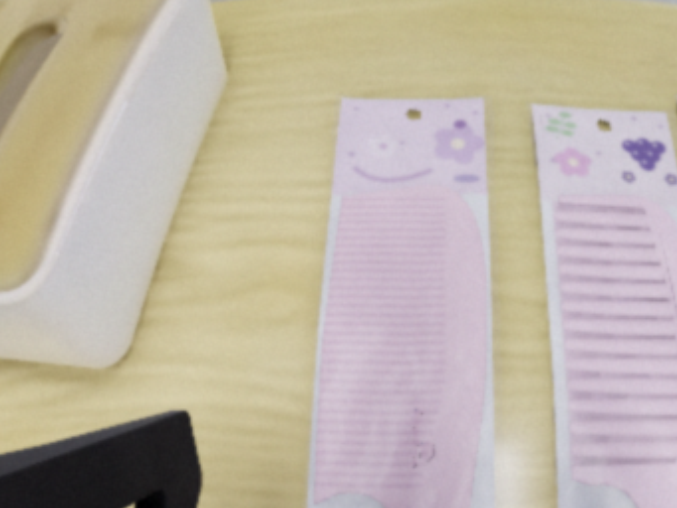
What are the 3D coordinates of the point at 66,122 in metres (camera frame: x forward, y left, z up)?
(0.201, 0.092, 0.047)

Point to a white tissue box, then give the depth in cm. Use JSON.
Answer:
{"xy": [161, 149], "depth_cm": 23.1}

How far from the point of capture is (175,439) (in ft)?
0.303

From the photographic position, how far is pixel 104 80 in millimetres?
209

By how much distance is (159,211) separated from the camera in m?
0.237

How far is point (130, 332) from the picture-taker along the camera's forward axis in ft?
0.727

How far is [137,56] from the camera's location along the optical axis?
0.696ft

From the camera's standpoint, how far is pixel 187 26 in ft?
0.766

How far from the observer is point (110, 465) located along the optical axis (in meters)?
0.072

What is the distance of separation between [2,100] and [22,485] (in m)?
0.247

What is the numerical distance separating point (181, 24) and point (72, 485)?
0.201 m

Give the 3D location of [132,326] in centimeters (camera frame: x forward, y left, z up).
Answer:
(22.3, 7.5, -2.4)

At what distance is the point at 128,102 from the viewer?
200mm
